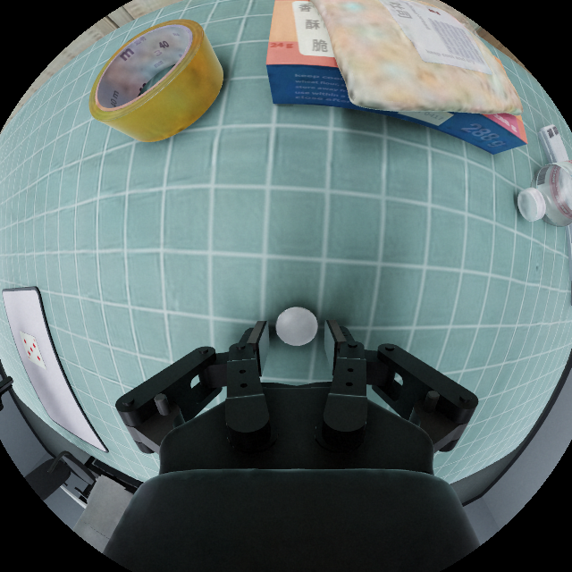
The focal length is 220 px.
### Need depth of the white board at column 36, row 323 from the camera.
6.7 inches.

### From where this photo was taken, how far away is point column 469, row 188?
4.9 inches.

### distance camera point column 500, row 413
7.0 inches.

### In the actual world, the small round disc at column 301, row 325 is how far from the white board at column 36, row 323?
14.5 inches.

### What's the z-distance of the yellow tape roll at column 155, row 114 from the camera?
3.6 inches.

### From the camera's point of view, is the small round disc at column 301, row 325 more than 3.2 inches away? Write 1 for yes and 0 for no.
1

### Tell me if point column 179, row 290 is nearer to the camera than 3 inches. Write 1 for yes and 0 for no.
0

